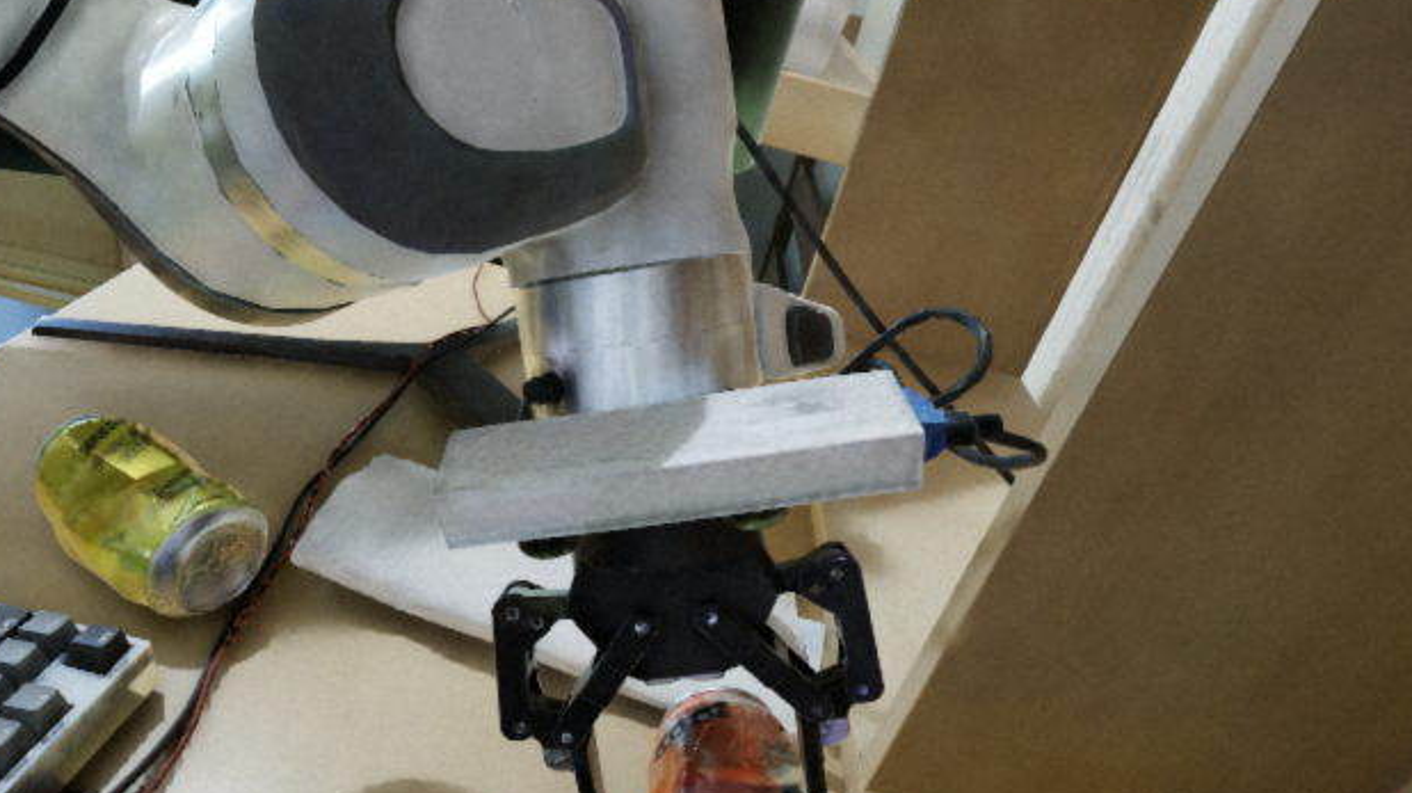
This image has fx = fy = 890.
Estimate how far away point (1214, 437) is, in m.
0.313
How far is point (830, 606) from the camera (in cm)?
33.5
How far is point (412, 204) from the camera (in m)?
0.220
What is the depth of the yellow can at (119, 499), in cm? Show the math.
Real span ≈ 12.3 cm
Edge pixels: (43, 444), (244, 589)
Span in the image = √((244 − 43)² + (589 − 444)²) = 248 px
Distance = focal length × real span / span in the image = 890 × 12.3 / 248 = 44.1 cm
